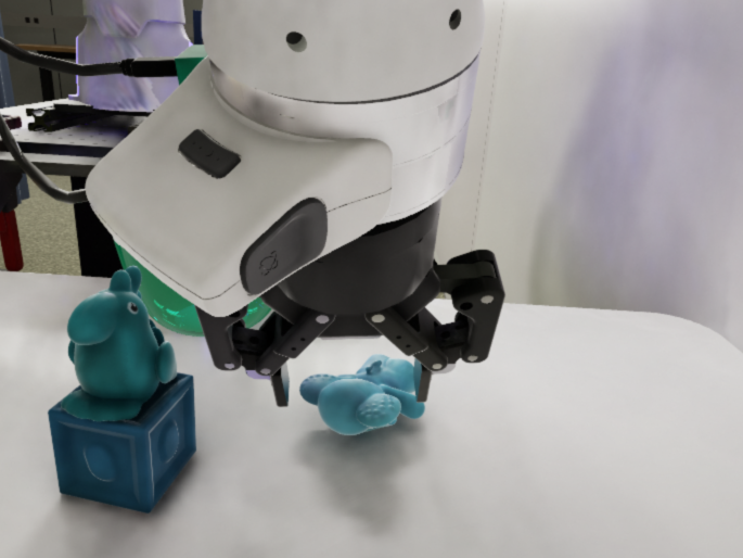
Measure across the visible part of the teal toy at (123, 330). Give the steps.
Real span ≈ 7.8 cm
Edge pixels: (116, 421), (128, 267)
Span in the image = sqrt((128 - 116)^2 + (421 - 267)^2) = 154 px
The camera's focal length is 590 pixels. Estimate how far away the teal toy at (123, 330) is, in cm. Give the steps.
Depth = focal length * real span / span in the image = 590 * 7.8 / 154 = 29.9 cm
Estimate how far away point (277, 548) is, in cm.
29.2
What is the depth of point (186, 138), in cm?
17.2
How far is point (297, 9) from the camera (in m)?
0.143
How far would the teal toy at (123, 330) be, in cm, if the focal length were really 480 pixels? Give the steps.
Depth = focal length * real span / span in the image = 480 * 7.8 / 154 = 24.3 cm
